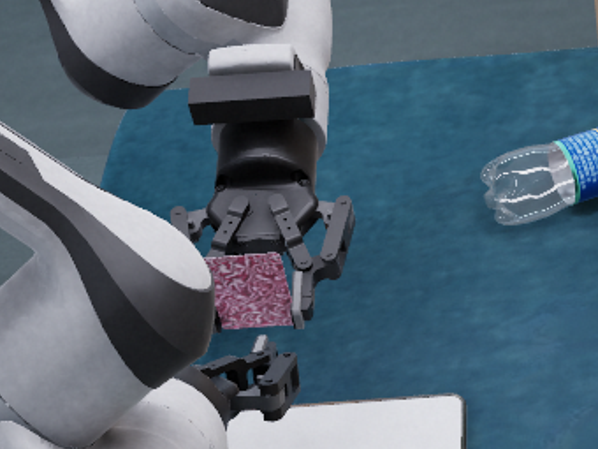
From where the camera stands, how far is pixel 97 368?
3.954ft

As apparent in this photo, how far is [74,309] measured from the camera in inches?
47.18

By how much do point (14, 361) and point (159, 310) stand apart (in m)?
0.08

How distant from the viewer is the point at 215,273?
5.345 feet

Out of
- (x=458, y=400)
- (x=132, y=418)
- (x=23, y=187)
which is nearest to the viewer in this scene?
(x=23, y=187)

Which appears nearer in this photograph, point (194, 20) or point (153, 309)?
point (153, 309)

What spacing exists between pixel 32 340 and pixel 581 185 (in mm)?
900

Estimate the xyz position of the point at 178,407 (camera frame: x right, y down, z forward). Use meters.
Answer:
(-0.068, 0.104, 1.319)

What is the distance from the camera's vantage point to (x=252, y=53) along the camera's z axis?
1.70 metres

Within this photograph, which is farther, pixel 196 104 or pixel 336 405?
pixel 336 405

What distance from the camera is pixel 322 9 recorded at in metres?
1.81

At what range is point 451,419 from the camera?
1.82 m

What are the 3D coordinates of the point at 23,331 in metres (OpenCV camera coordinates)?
(-0.143, 0.056, 1.209)

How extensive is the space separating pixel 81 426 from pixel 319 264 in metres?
0.47

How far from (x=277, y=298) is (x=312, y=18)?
0.26 meters

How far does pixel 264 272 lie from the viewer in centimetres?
162.5

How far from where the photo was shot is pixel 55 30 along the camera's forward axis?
1.81 metres

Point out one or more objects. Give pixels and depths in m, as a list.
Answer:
- clear bottle (535, 173): 2.001 m
